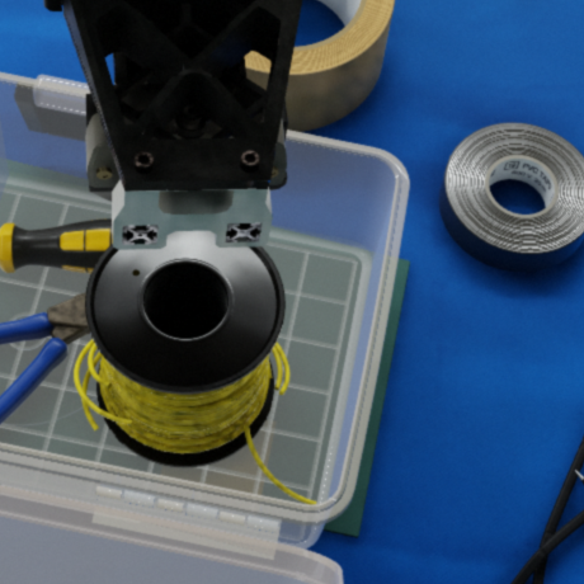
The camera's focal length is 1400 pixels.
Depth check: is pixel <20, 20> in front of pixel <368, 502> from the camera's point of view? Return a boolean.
False
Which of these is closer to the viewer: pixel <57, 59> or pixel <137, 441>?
Pixel <137, 441>.
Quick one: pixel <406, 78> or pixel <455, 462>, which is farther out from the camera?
Pixel <406, 78>.
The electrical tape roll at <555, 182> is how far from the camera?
69.0 centimetres.
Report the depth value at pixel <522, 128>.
70.4 centimetres.
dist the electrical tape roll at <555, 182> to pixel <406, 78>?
10.3 centimetres.
